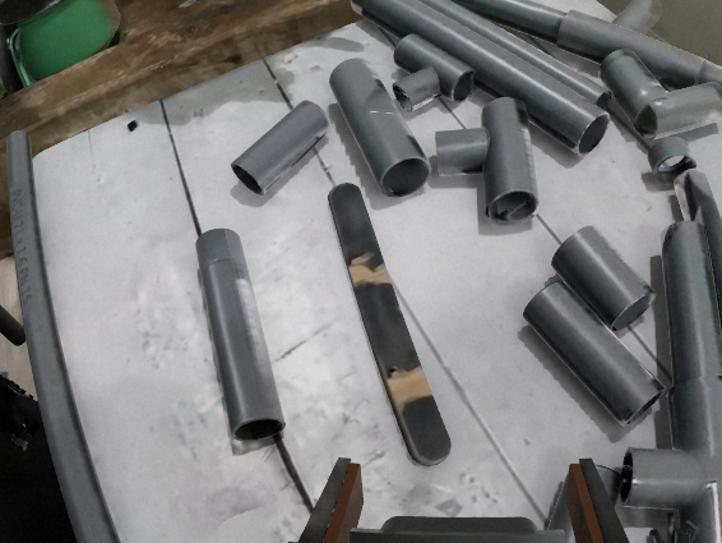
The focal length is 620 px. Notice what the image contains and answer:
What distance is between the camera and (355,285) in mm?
336

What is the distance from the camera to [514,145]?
1.114 ft

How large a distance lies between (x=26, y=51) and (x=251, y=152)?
588 millimetres

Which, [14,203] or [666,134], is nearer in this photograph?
[666,134]

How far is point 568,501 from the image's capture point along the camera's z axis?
168 mm

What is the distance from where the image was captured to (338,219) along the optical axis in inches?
14.26

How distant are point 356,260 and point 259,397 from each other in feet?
0.329

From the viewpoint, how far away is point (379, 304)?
0.327 meters

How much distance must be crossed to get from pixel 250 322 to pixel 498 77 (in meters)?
0.221

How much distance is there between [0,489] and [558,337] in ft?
1.553

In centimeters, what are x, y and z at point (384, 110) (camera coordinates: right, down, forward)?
(1.3, -9.7, 36.5)

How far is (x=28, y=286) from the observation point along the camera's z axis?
34.5cm

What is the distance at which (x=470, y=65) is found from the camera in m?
0.393

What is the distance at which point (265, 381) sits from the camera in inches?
11.50

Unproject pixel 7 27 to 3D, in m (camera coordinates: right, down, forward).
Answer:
(-0.498, -0.304, 0.705)
